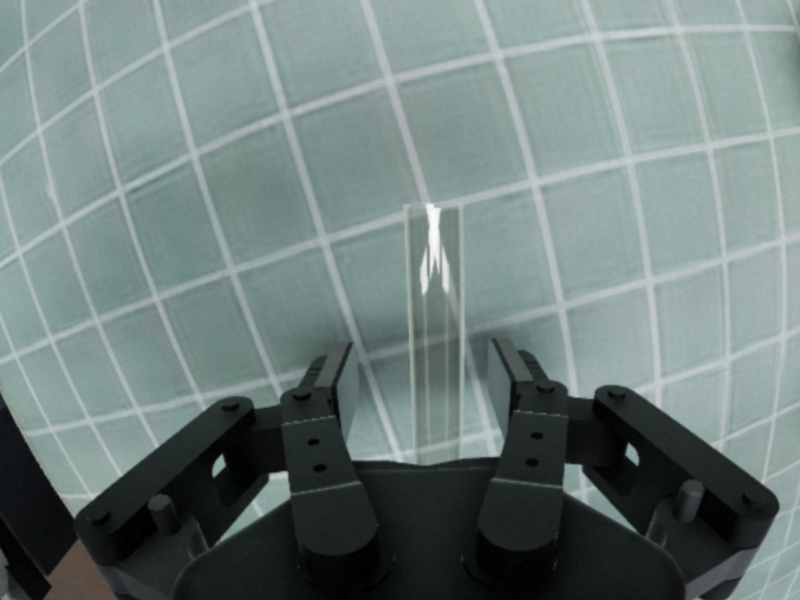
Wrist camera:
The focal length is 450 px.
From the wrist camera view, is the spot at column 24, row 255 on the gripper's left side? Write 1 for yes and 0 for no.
1

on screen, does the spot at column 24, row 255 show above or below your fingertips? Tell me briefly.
The spot at column 24, row 255 appears above the fingertips in the frame.

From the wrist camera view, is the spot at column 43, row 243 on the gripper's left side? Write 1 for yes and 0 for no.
1

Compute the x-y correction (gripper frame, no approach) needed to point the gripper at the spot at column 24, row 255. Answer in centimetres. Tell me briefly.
Shift 19.2 cm left and 4.3 cm up.

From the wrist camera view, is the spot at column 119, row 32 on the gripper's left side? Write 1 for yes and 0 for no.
1

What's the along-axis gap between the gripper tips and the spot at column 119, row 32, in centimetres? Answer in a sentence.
Counting only the direction the gripper points, the spot at column 119, row 32 is ahead of the jaw tips by 1.6 cm.

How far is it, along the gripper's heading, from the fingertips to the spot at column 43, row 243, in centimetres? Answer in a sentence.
The gripper's remaining advance to be level with the spot at column 43, row 243 is 1.6 cm.

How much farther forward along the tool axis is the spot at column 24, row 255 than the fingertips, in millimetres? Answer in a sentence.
Along the gripper's pointing direction, the spot at column 24, row 255 lies ahead of the fingertips by 17 mm.

